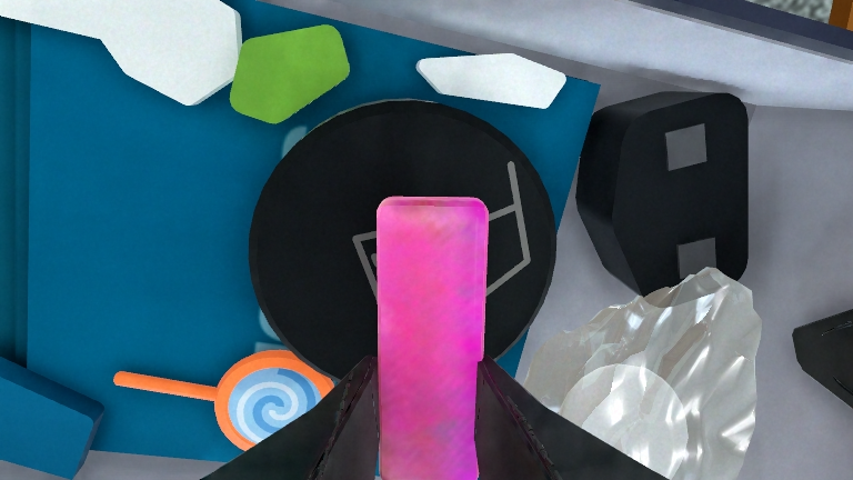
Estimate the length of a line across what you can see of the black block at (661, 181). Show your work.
Real size ≈ 6.5 cm
Edge pixels: (661, 91), (661, 287)
Size in the image = 287 − 91 = 196 px
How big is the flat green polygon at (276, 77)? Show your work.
Real size ≈ 3.3 cm
Edge pixels: (232, 86), (348, 64)
Size in the image = √((348 − 232)² + (86 − 64)²) = 118 px
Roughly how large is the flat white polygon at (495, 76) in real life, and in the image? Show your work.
Real size ≈ 4.5 cm
Edge pixels: (416, 65), (563, 86)
Size in the image = √((563 − 416)² + (86 − 65)²) = 148 px
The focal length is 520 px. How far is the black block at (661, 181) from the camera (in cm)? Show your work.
Depth = focal length × real size / size in the image = 520 × 6.5 / 196 = 17.2 cm
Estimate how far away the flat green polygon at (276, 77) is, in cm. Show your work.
Depth = focal length × real size / size in the image = 520 × 3.3 / 118 = 14.5 cm
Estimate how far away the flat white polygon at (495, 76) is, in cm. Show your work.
Depth = focal length × real size / size in the image = 520 × 4.5 / 148 = 15.8 cm
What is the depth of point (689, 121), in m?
0.16
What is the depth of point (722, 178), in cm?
16.3
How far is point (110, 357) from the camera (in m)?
0.17
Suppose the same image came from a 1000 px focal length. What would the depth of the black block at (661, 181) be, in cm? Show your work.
Depth = focal length × real size / size in the image = 1000 × 6.5 / 196 = 33.2 cm
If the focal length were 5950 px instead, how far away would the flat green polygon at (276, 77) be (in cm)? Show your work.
Depth = focal length × real size / size in the image = 5950 × 3.3 / 118 = 166.4 cm
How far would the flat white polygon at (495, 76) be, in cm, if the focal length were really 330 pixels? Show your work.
Depth = focal length × real size / size in the image = 330 × 4.5 / 148 = 10.0 cm
